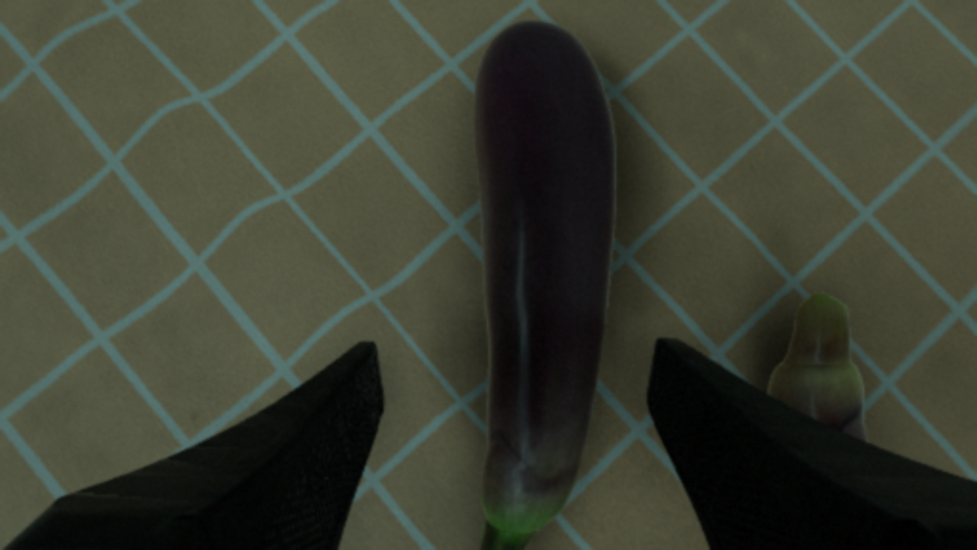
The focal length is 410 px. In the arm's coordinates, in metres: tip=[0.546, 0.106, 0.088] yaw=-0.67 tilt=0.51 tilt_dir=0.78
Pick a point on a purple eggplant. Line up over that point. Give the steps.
Purple eggplant: at (569, 224)
Where the gripper would land: (508, 358)
Offset right in the picture ~ 0.014 m
Offset up in the picture ~ 0.039 m
Picture right, in the arm's axes = (cos(yaw), sin(yaw)) = (cos(-0.67), sin(-0.67)) = (0.784, -0.621)
Picture up, in the arm's axes = (-sin(yaw), cos(yaw)) = (0.621, 0.784)
Move = offset right * picture right + offset up * picture up = 0.014 * (0.784, -0.621) + 0.039 * (0.621, 0.784) = (0.035, 0.022) m
Target = tip + move = (0.546, 0.106) + (0.035, 0.022) = (0.581, 0.128) m
Distance to move = sqrt(0.035**2 + 0.022**2) = 0.041 m
Already lined up (within 0.02 m)? 0.041 >= 0.02, so no
